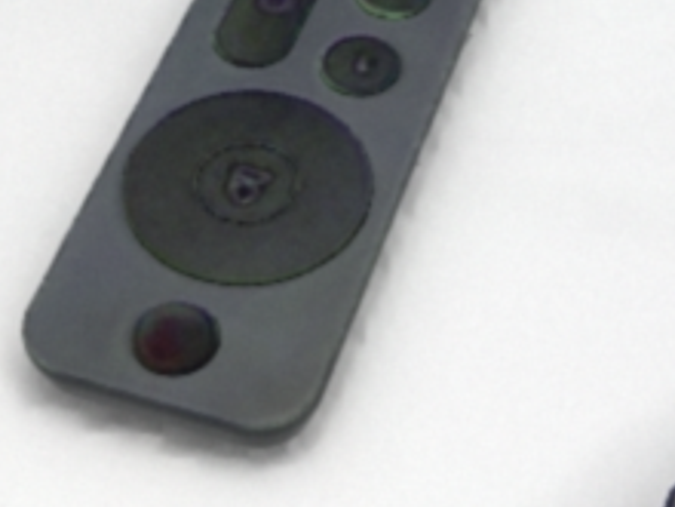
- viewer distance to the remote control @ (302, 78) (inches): 11
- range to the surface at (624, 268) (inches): 11
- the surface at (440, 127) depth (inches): 12
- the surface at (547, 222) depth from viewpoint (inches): 11
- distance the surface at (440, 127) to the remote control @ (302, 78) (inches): 1
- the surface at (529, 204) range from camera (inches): 11
